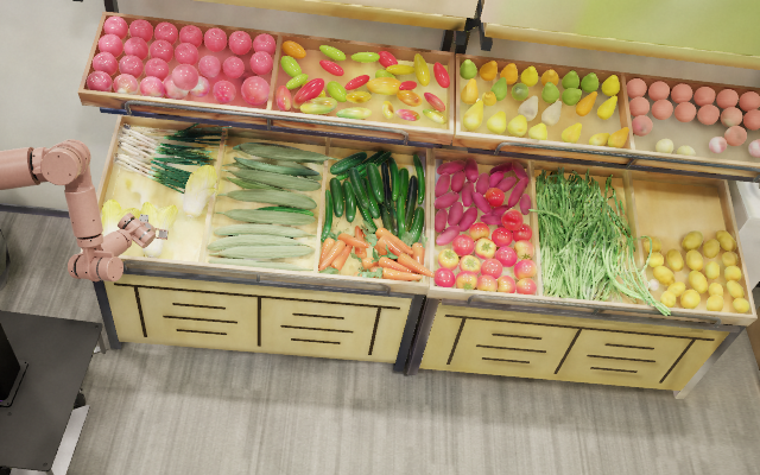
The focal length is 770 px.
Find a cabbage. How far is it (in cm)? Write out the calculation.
Location: (203, 190)
Edge pixels: (200, 167), (200, 214)
Size in the image = 214 - 167 = 47 px
Real size ≈ 16.9 cm
Depth = focal length · real size / size in the image = 770 · 16.9 / 47 = 276.9 cm
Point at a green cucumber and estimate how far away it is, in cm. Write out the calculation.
Location: (255, 194)
Edge pixels: (229, 191), (316, 203)
Size in the image = √((316 - 229)² + (203 - 191)²) = 88 px
Real size ≈ 32.2 cm
Depth = focal length · real size / size in the image = 770 · 32.2 / 88 = 281.8 cm
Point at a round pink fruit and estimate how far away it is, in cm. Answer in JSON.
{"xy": [179, 74], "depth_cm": 238.9}
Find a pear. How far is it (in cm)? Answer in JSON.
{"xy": [476, 118], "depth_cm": 250.6}
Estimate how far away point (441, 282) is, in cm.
269.5
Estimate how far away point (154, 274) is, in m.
2.66
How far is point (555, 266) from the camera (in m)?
2.79
